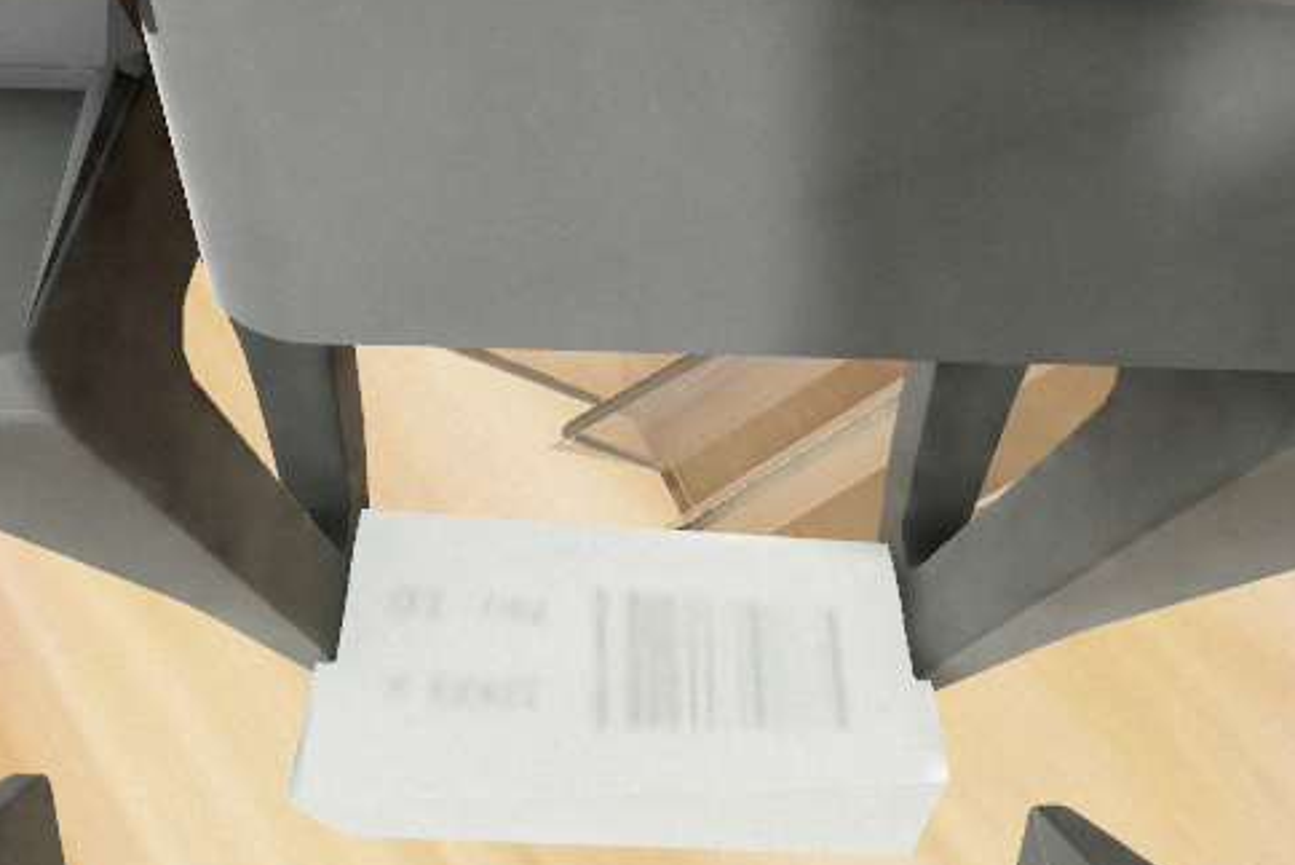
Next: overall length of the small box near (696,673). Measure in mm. 56
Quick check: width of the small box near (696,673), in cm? 3
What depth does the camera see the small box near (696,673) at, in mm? 124
